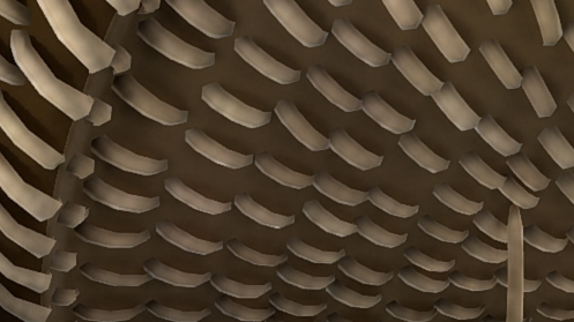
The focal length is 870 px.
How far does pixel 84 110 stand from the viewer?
74mm

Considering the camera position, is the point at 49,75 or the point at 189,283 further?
the point at 189,283

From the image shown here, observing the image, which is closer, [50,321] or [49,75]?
[49,75]

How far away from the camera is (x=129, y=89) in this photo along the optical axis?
78mm

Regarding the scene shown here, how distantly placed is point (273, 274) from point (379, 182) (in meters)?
0.017

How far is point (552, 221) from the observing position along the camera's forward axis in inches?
4.00

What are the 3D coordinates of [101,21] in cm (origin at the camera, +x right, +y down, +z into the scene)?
(-1.5, -1.1, 7.0)

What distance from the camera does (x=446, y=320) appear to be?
111 millimetres

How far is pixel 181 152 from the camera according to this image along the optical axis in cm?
8.6

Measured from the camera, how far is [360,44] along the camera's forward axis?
0.079 meters

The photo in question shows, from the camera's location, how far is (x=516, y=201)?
96mm

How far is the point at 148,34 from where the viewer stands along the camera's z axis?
75mm

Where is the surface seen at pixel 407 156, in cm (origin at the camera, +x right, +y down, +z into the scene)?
(1.2, 0.0, 9.1)

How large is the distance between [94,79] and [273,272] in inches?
1.39

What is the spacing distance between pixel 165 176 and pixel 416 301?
0.124 ft

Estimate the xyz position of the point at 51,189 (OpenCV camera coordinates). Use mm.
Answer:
(-21, 3, 80)

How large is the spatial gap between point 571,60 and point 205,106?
1.44 inches

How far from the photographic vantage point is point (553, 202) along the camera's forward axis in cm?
9.9
